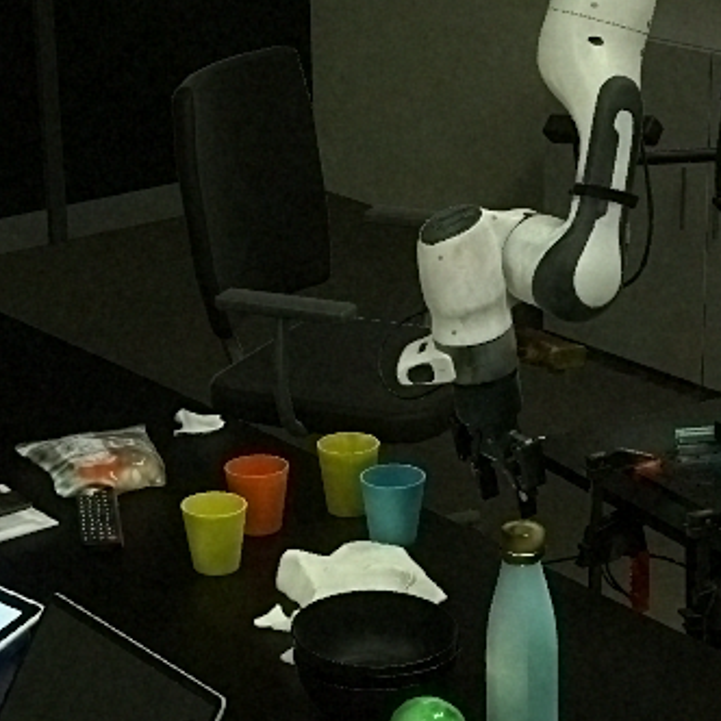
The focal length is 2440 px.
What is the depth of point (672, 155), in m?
3.114
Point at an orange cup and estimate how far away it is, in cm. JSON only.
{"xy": [257, 478], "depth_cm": 299.0}
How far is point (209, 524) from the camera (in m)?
2.890
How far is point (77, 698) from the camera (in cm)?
236.9
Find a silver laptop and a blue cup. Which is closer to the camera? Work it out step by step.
Silver laptop: at (72, 717), depth ≈ 236.5 cm
Blue cup: at (383, 496), depth ≈ 293.8 cm
Comparison: 236.5 < 293.8
Closer to the camera: silver laptop
